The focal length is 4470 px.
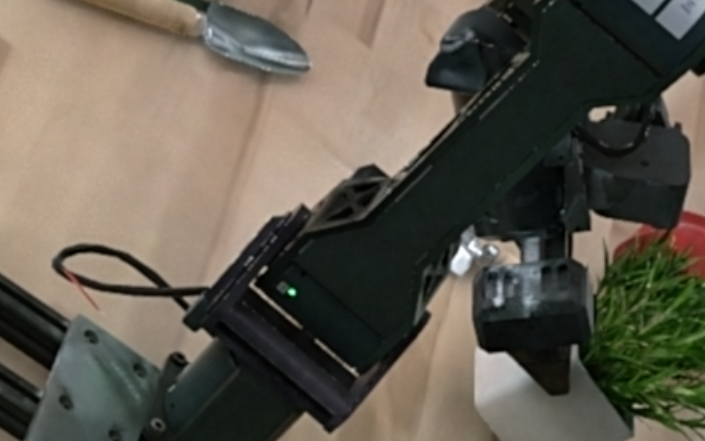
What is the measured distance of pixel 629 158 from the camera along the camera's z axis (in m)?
2.28

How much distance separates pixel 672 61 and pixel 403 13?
692mm

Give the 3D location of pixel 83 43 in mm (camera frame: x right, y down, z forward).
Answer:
(-144, -95, 2401)

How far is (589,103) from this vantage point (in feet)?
6.51

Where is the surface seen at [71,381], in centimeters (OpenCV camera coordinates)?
(-13.6, 7.8, 216.1)

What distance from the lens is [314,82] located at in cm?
251.4

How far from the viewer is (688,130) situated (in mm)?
2733

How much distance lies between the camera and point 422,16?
8.629 feet

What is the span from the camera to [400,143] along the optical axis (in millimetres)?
2528

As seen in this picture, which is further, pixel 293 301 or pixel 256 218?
pixel 256 218

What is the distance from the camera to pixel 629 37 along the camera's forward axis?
76.44 inches

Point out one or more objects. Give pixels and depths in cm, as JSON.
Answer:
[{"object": "green potted plant", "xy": [606, 384], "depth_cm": 235.4}, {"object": "trowel", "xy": [277, 48], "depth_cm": 250.2}]

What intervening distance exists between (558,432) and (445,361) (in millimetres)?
84

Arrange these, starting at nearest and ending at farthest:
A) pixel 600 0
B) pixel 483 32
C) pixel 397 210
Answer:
1. pixel 600 0
2. pixel 397 210
3. pixel 483 32

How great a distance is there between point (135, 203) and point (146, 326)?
3.50 inches

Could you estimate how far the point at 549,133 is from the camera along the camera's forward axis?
200.6 centimetres

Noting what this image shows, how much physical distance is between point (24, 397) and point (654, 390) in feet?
1.17

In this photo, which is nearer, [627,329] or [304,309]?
[304,309]
